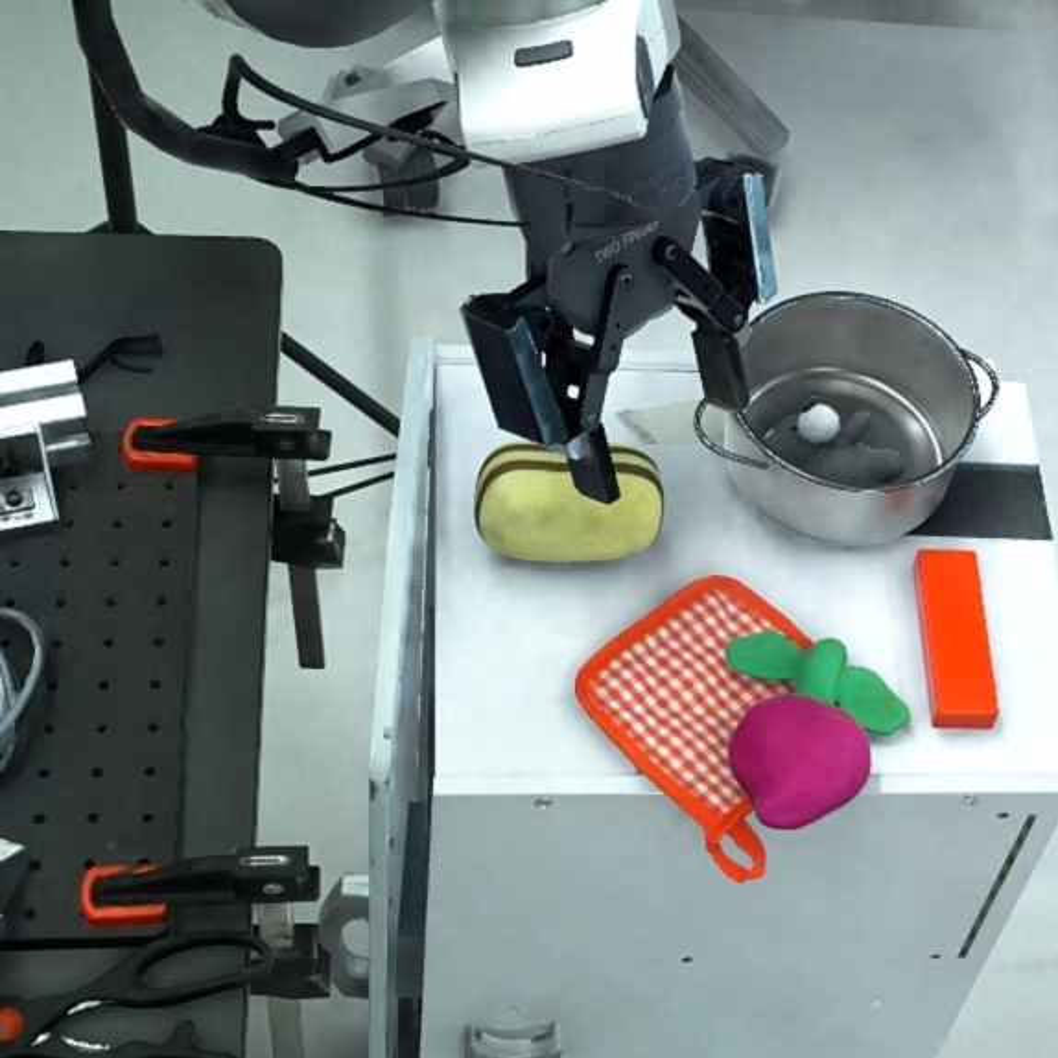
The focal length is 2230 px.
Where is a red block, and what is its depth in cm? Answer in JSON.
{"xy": [942, 638], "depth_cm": 103.4}
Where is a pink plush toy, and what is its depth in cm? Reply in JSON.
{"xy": [799, 736], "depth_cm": 95.6}
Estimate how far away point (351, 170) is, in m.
2.311
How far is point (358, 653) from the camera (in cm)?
197.0
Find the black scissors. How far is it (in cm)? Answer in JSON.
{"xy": [17, 1023], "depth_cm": 100.4}
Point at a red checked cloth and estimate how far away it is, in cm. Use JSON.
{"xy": [666, 695], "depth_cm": 100.9}
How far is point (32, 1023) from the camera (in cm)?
100.7
